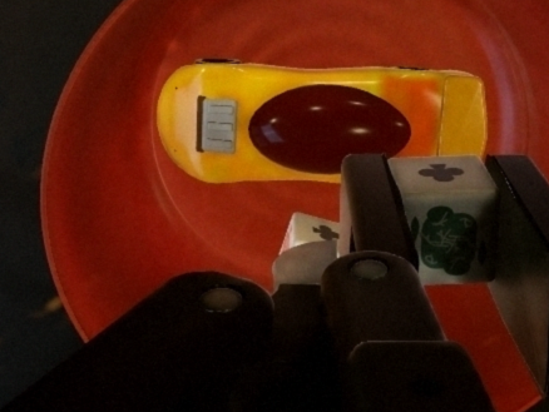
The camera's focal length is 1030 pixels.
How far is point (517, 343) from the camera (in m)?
0.15
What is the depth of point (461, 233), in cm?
15.9
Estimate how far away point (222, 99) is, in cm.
22.7
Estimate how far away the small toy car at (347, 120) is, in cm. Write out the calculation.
True span ≈ 7.4 cm
Endpoints: (156, 120), (487, 120)
Apparent span = 487 - 156 = 331 px
Depth = focal length × true span / apparent span = 1030 × 7.4 / 331 = 23.0 cm
